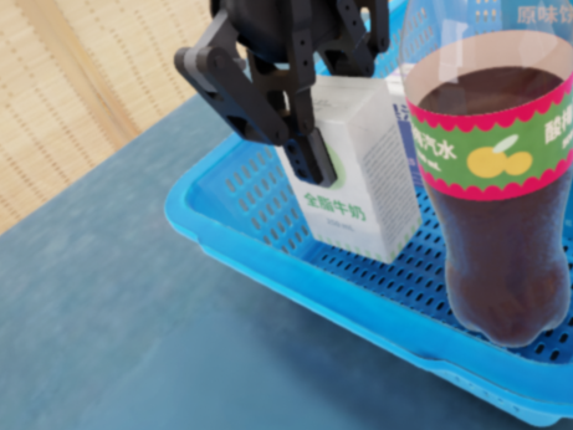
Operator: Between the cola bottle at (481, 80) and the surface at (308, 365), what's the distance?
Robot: 21.2 cm
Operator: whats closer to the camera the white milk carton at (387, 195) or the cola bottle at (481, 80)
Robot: the cola bottle
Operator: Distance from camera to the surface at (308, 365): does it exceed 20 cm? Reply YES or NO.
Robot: YES
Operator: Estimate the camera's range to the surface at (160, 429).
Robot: 31.5 cm
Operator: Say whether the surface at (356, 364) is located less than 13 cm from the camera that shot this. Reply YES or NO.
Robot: NO
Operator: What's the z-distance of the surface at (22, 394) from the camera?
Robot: 38.1 cm
